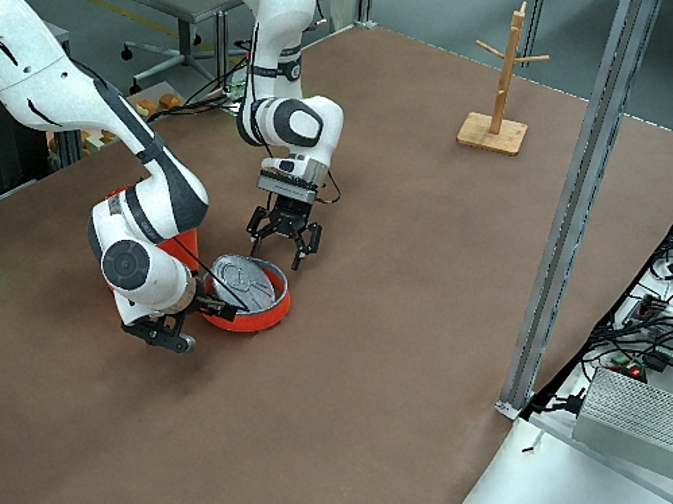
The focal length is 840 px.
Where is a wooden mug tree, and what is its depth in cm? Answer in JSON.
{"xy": [495, 140], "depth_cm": 217.5}
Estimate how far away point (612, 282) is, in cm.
176.7
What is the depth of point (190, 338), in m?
1.346
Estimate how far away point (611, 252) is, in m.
1.848
